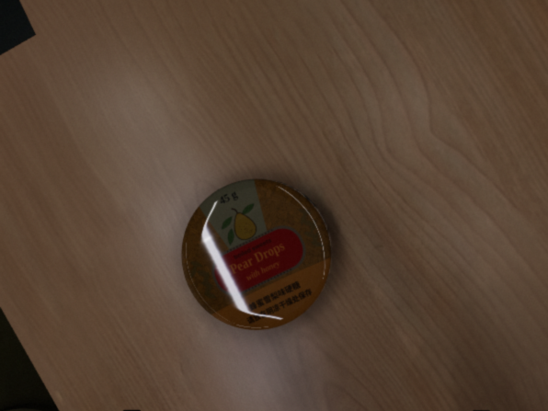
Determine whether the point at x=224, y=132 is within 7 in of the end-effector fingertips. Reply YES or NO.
YES
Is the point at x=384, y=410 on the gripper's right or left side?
Right
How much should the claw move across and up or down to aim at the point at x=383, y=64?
2 in right, 4 in up
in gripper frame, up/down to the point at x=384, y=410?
2 in down
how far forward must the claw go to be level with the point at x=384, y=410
2 in
